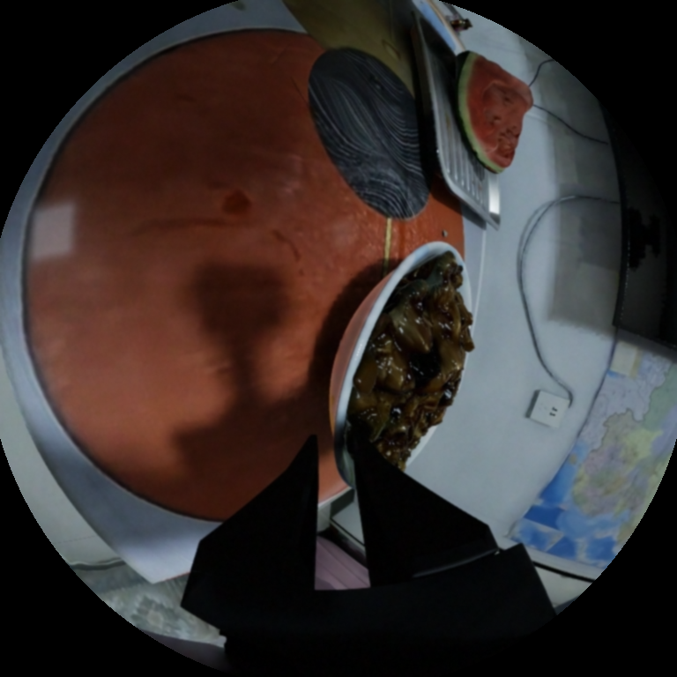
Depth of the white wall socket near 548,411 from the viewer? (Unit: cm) Roughly 45.1 centimeters.
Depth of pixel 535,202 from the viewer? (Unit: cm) Roughly 39.7 centimeters.
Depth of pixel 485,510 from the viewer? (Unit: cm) Roughly 60.8 centimeters.
